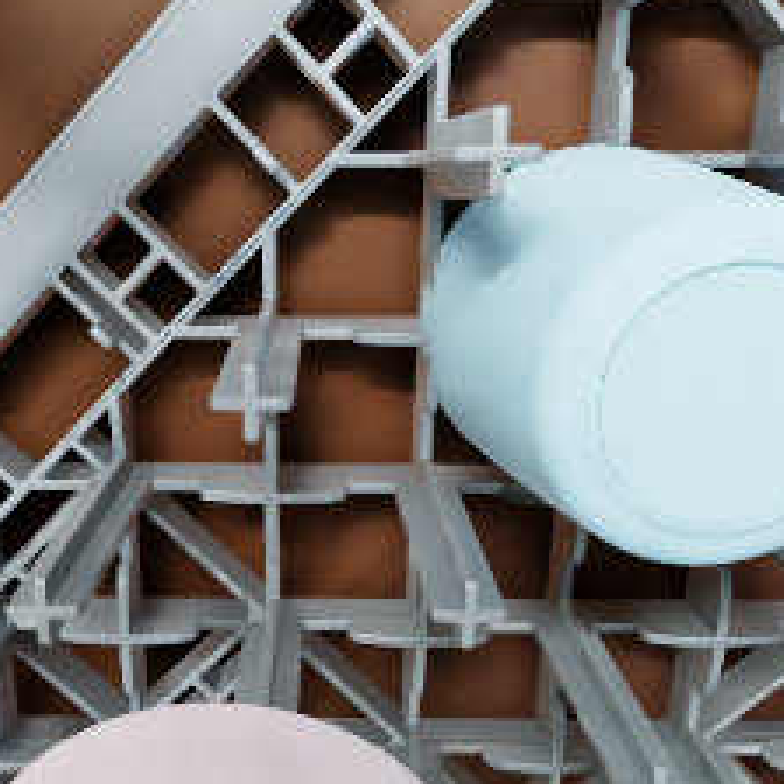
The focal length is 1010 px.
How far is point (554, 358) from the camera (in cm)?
15.1
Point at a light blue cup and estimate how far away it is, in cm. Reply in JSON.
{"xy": [589, 372], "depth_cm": 15.0}
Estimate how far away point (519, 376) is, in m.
0.16
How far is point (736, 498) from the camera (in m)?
0.16
